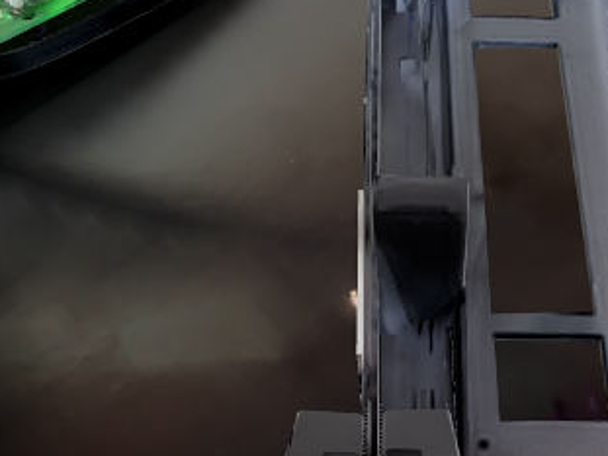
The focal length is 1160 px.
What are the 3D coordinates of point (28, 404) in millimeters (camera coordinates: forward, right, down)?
(302, -70, 45)

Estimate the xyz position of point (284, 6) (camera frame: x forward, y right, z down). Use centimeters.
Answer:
(38.1, -0.6, -7.3)

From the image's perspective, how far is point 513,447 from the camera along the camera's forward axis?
154 millimetres

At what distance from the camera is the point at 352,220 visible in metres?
0.309

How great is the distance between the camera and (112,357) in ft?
0.997

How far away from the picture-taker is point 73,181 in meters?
0.355

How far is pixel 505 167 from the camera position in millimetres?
305

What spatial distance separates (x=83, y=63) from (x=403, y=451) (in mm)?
290

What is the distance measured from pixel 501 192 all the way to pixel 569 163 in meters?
0.020

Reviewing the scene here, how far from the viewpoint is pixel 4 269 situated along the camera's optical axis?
338 mm

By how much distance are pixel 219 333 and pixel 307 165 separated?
5.8cm

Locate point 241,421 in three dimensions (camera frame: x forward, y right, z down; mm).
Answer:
(278, -15, 46)

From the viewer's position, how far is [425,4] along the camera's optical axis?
0.724ft

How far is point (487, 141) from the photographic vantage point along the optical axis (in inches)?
12.32

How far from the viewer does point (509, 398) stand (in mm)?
259
